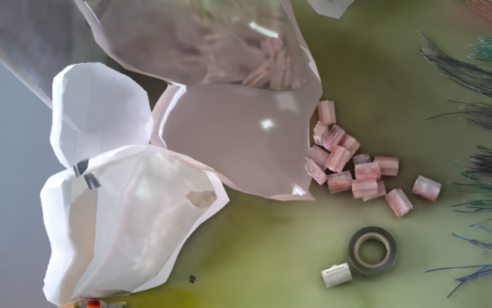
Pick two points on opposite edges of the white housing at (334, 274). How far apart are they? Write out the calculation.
Actual size ≈ 3.3 cm
Endpoints: (323, 278), (349, 270)
Apparent size = √((349 − 323)² + (278 − 270)²) = 27 px
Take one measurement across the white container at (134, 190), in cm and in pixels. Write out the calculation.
Actual size ≈ 27.2 cm
Endpoints: (131, 78), (137, 291)
Apparent size = √((137 − 131)² + (291 − 78)²) = 213 px
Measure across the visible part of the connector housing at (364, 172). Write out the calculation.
Actual size ≈ 3.1 cm
Endpoints: (355, 174), (379, 170)
Apparent size = √((379 − 355)² + (174 − 170)²) = 24 px
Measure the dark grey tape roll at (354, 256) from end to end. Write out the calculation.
Actual size ≈ 6.0 cm
Endpoints: (372, 226), (372, 275)
Apparent size = 275 − 226 = 49 px
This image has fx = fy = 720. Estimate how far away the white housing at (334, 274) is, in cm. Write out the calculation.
Depth = focal length × actual size ÷ apparent size = 720 × 3.3 ÷ 27 = 88.0 cm
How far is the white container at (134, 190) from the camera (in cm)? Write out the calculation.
Depth = focal length × actual size ÷ apparent size = 720 × 27.2 ÷ 213 = 91.9 cm
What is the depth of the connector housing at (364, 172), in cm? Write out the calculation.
Depth = focal length × actual size ÷ apparent size = 720 × 3.1 ÷ 24 = 93.0 cm
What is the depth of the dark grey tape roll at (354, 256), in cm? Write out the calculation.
Depth = focal length × actual size ÷ apparent size = 720 × 6.0 ÷ 49 = 88.2 cm
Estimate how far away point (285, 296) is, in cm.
90.6
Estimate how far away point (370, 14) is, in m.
1.026
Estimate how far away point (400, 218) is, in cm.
91.3
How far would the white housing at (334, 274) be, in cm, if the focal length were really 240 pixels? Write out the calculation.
Depth = focal length × actual size ÷ apparent size = 240 × 3.3 ÷ 27 = 29.3 cm
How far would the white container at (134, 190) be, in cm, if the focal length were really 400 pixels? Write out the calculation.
Depth = focal length × actual size ÷ apparent size = 400 × 27.2 ÷ 213 = 51.1 cm
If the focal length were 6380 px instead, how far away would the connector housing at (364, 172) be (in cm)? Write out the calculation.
Depth = focal length × actual size ÷ apparent size = 6380 × 3.1 ÷ 24 = 824.1 cm
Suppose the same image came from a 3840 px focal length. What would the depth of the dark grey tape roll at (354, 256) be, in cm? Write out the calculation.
Depth = focal length × actual size ÷ apparent size = 3840 × 6.0 ÷ 49 = 470.2 cm
